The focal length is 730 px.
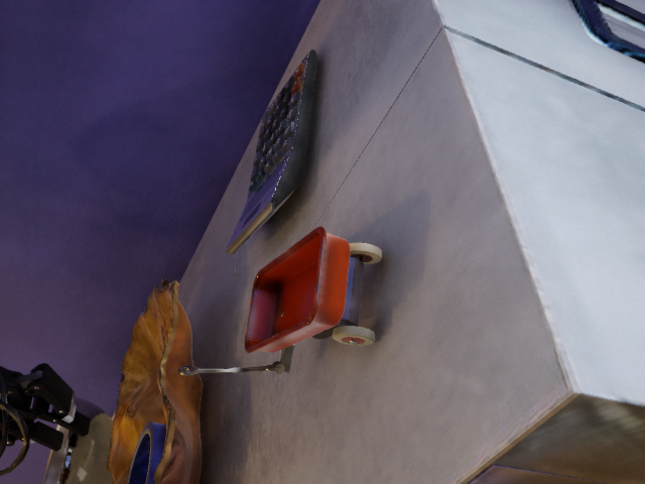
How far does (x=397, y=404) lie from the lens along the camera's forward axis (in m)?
0.330

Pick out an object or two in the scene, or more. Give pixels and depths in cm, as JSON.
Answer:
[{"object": "calculator", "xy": [294, 98], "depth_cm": 55.1}, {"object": "red toy wagon", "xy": [290, 297], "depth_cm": 41.7}]

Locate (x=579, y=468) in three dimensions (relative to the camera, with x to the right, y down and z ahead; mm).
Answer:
(97, 85, 275)

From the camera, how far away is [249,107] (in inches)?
28.27

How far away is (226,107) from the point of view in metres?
0.716

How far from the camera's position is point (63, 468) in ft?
2.662

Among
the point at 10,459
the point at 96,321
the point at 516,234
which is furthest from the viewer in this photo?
the point at 10,459

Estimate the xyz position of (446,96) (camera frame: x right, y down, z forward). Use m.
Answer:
(0.061, -0.072, 0.361)

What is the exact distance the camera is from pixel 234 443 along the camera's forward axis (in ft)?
1.728

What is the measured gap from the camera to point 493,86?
36.3 centimetres

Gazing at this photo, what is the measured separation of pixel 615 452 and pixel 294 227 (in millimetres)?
299

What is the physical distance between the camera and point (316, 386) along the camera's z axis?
0.417m

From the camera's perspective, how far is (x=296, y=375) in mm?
450

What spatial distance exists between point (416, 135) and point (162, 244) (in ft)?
1.698

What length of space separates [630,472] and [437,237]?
0.124 m

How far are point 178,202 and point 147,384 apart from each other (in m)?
0.199

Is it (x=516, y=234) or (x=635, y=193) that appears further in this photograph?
(x=635, y=193)

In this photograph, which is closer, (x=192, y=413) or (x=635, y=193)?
(x=635, y=193)
